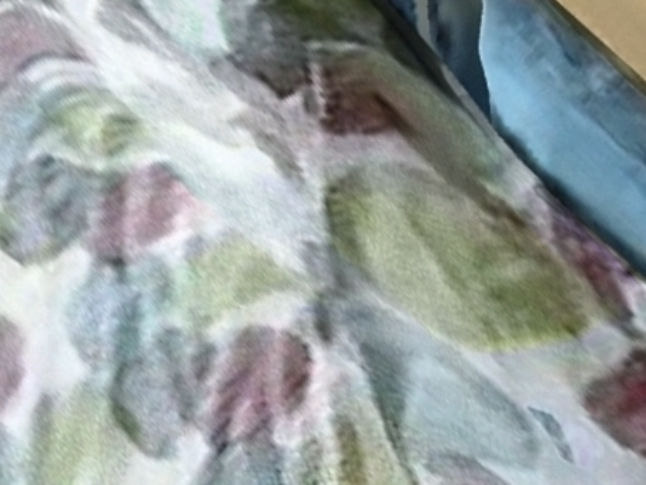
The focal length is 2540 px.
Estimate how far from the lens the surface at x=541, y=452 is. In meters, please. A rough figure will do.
2.1

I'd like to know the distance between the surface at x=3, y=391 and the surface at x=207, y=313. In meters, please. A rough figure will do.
0.3

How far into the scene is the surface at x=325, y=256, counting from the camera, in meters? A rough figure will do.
2.4

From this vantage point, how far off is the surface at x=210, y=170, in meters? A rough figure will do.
2.5

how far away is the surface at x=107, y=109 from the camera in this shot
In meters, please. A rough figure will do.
2.7

